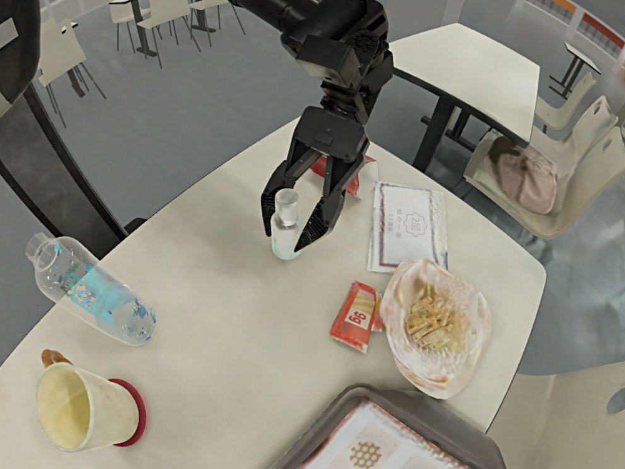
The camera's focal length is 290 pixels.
Checking: how far is the pink bag at (516, 164) from the brown serving tray at (460, 444) in inches?
Answer:
approximately 38.8 in
Checking: how far is the clear water bottle at (109, 309) from the spot at (369, 458) in inches?
Answer:
approximately 12.6 in
Checking: how far is the red packet at (354, 328) from the cream cup at (78, 401) in inches?
Answer:
approximately 14.4 in
